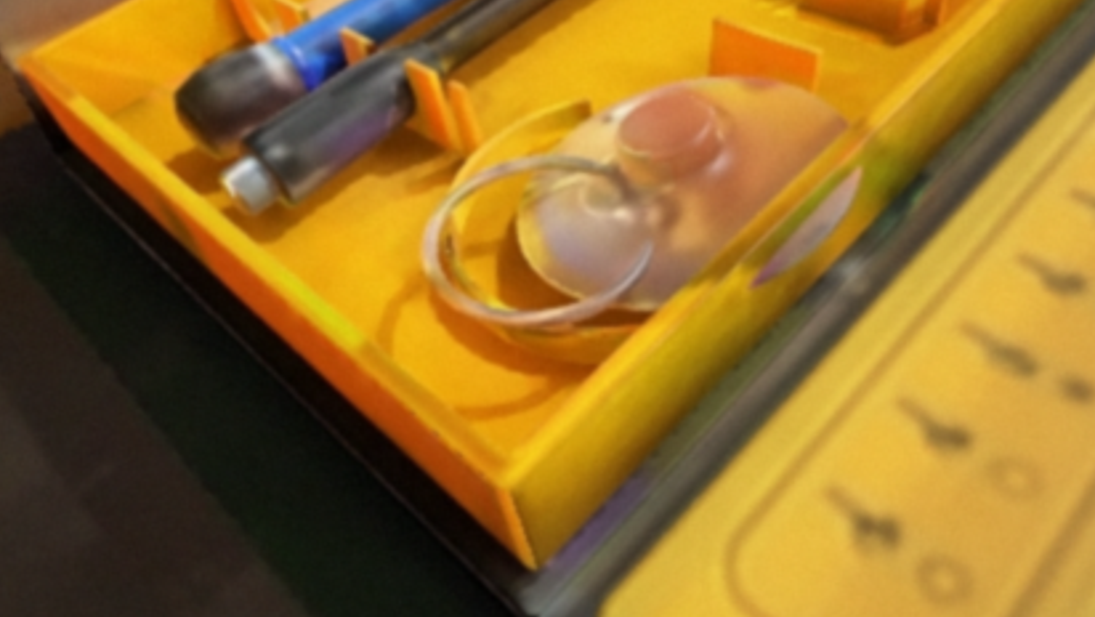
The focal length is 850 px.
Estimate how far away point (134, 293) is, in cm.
10.9
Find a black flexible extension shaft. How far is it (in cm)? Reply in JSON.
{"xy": [362, 113], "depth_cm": 10.3}
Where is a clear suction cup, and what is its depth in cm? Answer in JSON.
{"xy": [628, 174], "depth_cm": 8.4}
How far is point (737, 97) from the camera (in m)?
0.091
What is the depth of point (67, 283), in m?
0.113
